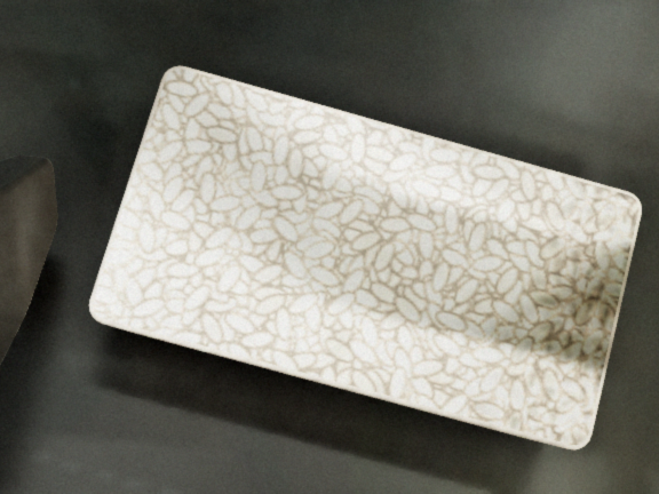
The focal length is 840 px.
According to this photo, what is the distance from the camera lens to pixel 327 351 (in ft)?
0.36

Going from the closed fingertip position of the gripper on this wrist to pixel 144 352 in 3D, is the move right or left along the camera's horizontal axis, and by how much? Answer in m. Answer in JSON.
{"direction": "left", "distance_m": 0.035}

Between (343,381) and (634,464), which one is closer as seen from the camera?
(343,381)

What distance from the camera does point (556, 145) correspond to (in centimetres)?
13.9

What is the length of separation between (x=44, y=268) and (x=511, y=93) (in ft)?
0.27

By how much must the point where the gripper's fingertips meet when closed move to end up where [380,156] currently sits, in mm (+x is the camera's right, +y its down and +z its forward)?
(1, -10, 0)

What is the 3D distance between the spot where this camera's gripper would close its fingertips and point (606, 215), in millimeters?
32

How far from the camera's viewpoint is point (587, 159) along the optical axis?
0.14m

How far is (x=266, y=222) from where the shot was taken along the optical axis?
0.11 m

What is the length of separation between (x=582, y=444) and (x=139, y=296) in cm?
6.2

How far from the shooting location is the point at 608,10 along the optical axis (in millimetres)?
143

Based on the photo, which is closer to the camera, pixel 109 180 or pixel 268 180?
pixel 268 180

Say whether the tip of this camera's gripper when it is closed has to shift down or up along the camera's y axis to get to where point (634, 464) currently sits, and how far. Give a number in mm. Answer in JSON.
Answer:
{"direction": "down", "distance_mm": 37}

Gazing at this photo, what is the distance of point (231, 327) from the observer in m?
0.11

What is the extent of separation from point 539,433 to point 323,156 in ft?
0.15

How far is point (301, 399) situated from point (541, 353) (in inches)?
1.53

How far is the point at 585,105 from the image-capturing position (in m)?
0.14

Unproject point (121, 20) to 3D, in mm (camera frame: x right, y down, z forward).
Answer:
(-34, -37, 139)

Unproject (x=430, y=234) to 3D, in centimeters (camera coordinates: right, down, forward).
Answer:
(1.4, -0.2, 11.4)

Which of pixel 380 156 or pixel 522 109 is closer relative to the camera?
pixel 380 156

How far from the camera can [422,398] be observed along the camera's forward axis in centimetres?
11.1

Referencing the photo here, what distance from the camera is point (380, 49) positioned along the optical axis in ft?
0.46

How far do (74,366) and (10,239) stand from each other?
3.6cm

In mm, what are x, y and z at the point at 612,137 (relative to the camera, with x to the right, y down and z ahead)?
(47, -18, 140)
